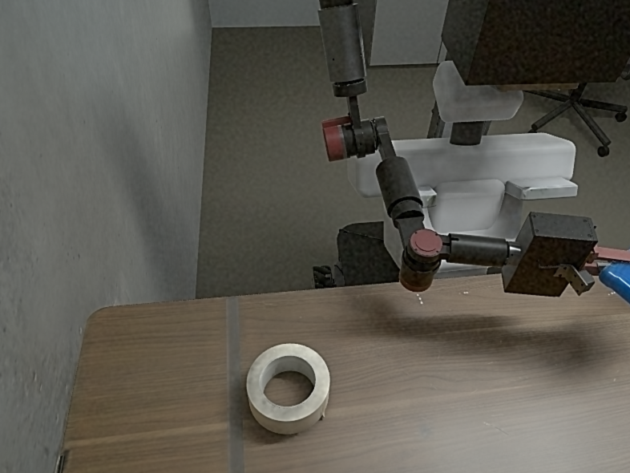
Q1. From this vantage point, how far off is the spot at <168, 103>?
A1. 1.65 m

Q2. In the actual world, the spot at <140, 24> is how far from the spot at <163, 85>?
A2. 0.26 m

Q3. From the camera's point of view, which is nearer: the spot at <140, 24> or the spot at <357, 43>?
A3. The spot at <357, 43>

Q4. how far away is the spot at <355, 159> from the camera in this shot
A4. 1.12 m

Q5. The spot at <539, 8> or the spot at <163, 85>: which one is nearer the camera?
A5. The spot at <539, 8>

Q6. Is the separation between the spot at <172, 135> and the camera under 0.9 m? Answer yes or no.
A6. No

